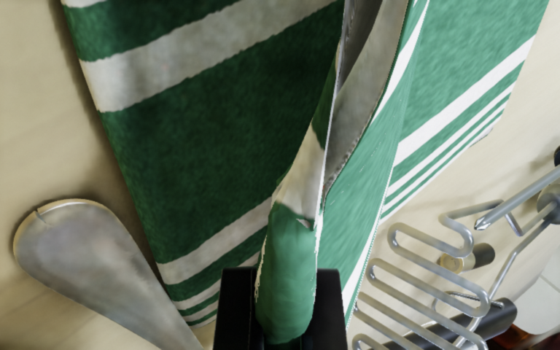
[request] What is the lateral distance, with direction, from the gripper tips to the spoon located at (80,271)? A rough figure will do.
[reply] Looks like 5 centimetres to the left.
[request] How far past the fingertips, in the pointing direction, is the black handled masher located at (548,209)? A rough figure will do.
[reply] The black handled masher located at (548,209): 22 centimetres.
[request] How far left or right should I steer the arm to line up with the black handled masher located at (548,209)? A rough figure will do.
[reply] 17 centimetres to the right, roughly.
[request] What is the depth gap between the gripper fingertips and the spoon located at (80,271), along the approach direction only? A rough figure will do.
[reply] Something like 3 centimetres.
